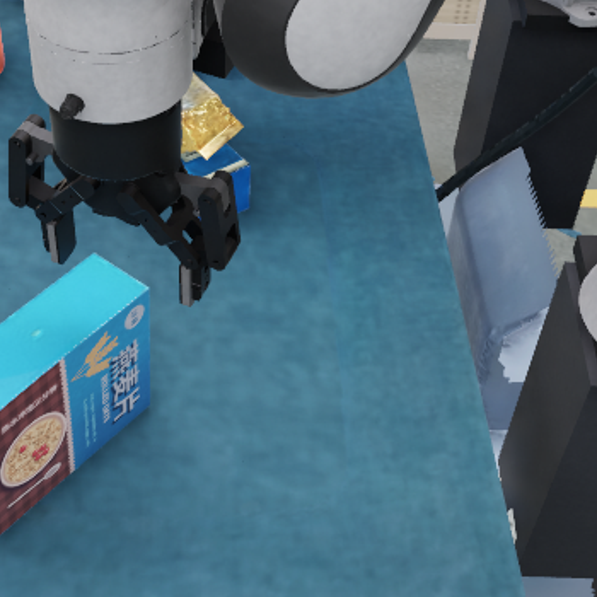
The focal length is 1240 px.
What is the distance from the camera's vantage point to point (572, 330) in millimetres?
1084

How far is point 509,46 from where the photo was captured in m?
1.382

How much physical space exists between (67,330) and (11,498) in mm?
131

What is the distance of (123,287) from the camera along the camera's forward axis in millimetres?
871

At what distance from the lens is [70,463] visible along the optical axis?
91.6 centimetres

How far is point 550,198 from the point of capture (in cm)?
155.7

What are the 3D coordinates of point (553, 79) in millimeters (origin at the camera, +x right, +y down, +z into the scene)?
(289, -249, 1417)

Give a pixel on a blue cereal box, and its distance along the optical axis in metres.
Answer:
(75, 338), 0.836 metres

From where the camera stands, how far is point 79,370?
0.852 metres

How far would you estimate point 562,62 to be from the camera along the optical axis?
139.9 cm

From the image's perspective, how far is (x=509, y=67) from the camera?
4.602ft

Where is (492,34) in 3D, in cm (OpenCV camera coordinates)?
(22.7, -30.9, 146.0)
